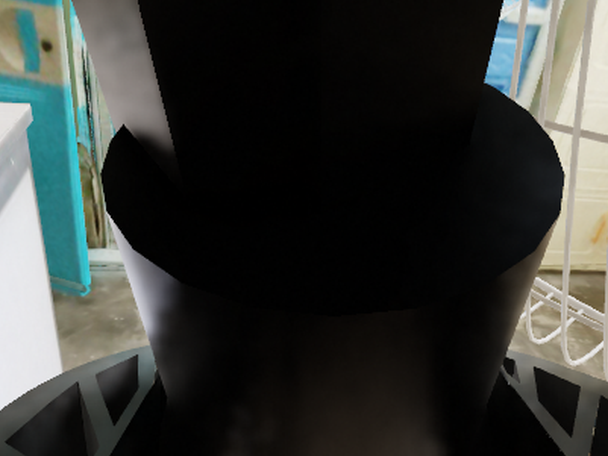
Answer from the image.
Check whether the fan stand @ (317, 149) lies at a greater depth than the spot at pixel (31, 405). nope
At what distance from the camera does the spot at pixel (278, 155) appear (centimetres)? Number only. 3.8
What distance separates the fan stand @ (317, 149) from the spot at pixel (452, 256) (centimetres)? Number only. 1.3
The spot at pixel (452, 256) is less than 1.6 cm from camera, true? nope
